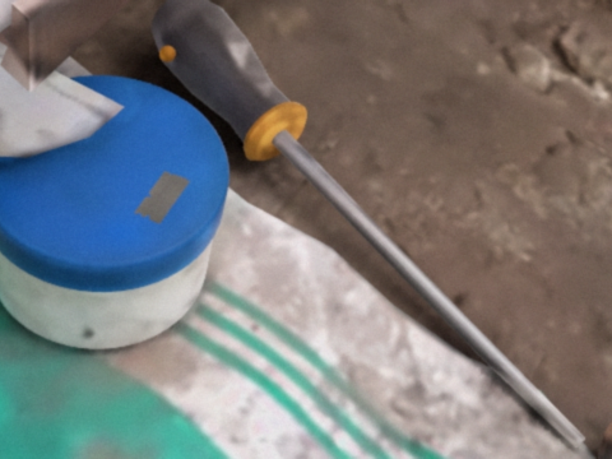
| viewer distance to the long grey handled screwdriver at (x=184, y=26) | 46.7 cm |
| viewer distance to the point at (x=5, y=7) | 26.8 cm |
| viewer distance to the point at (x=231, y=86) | 45.4 cm |
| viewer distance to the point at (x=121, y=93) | 38.9 cm |
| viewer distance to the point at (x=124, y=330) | 37.7 cm |
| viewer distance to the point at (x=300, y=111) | 45.1 cm |
